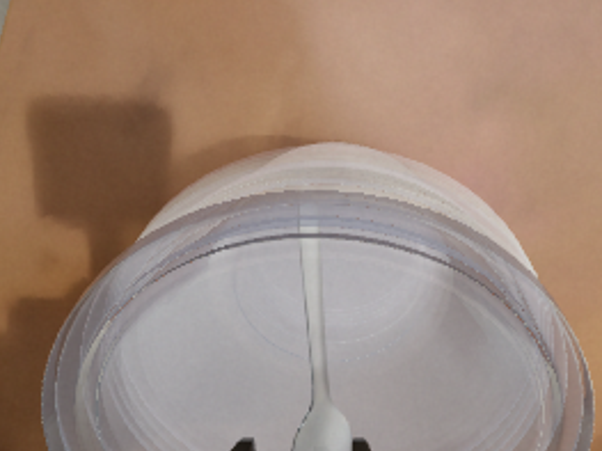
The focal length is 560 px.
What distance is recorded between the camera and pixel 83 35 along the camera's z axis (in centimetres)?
18.9

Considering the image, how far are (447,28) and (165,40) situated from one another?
9.1cm

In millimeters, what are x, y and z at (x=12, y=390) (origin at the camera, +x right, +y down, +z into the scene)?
(-128, 74, 260)

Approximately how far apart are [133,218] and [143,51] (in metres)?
0.062

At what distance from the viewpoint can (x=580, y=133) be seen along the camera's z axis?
0.187m

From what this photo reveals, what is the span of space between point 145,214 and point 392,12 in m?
0.114

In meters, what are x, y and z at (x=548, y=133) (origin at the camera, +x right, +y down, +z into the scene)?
(0.087, -0.032, 0.188)

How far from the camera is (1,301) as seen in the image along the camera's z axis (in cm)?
23.9

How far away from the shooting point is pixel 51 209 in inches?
8.58

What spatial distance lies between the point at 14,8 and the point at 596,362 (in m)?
0.256

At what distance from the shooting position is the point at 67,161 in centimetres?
20.9

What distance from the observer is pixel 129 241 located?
0.726 ft

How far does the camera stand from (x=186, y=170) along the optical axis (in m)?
0.206

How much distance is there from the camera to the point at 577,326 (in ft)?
0.728

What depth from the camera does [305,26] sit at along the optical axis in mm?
181

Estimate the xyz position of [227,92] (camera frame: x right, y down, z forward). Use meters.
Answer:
(-0.024, -0.045, 0.192)

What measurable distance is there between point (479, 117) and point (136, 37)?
0.382 ft
